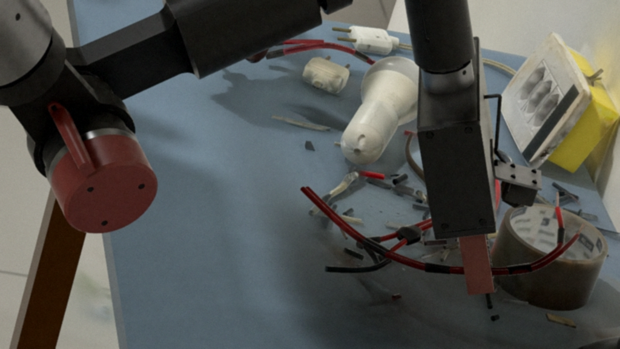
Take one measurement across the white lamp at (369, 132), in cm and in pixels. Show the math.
Actual size ≈ 3.6 cm
Endpoints: (350, 121), (388, 144)
Apparent size = √((388 - 350)² + (144 - 121)²) = 44 px
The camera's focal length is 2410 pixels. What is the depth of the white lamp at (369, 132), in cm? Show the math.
Depth = focal length × actual size / apparent size = 2410 × 3.6 / 44 = 197.2 cm
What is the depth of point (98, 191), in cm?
150.5
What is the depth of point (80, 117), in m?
1.524
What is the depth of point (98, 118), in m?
1.525
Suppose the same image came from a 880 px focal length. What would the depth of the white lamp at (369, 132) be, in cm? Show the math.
Depth = focal length × actual size / apparent size = 880 × 3.6 / 44 = 72.0 cm
